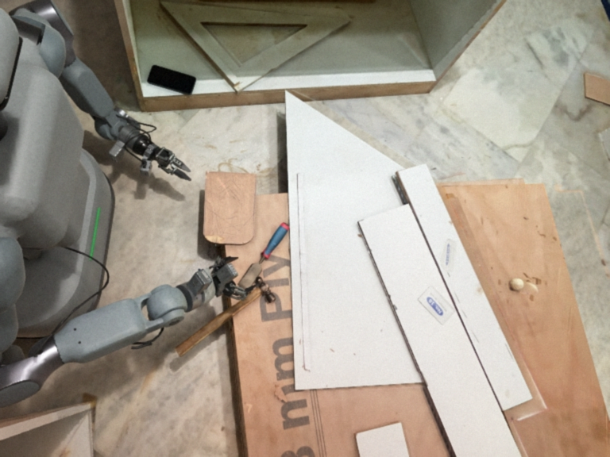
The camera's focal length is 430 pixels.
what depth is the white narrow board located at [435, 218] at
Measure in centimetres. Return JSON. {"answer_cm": 155}
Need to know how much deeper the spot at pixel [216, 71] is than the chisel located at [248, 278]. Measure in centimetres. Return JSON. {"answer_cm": 25}
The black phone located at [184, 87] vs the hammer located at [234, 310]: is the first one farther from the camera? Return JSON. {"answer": true}
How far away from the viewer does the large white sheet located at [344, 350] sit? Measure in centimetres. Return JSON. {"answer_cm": 138}
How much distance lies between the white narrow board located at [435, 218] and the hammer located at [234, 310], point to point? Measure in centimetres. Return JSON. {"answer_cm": 77}
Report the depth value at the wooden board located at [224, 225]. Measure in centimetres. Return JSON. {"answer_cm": 142}
